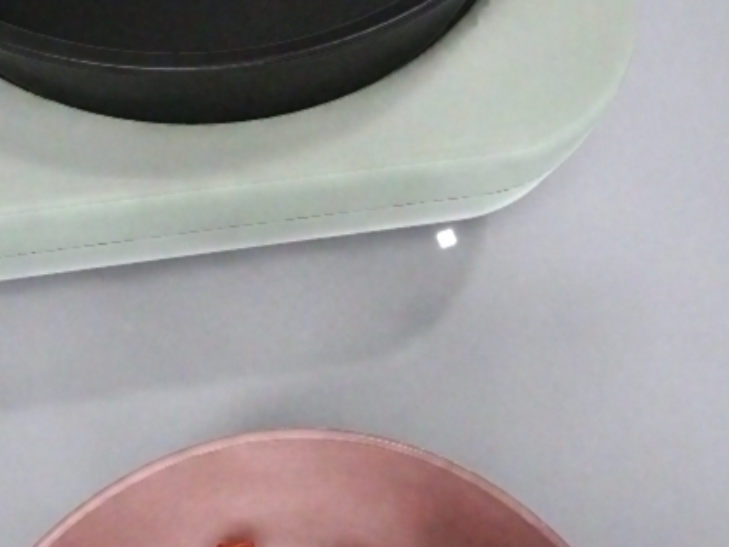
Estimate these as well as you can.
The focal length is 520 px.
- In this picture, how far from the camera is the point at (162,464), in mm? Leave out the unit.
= 83
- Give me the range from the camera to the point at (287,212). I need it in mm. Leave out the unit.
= 117
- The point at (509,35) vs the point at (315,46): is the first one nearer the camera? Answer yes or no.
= No.
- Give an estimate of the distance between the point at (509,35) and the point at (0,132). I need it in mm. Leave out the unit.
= 110
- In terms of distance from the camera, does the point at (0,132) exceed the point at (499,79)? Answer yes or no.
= No.
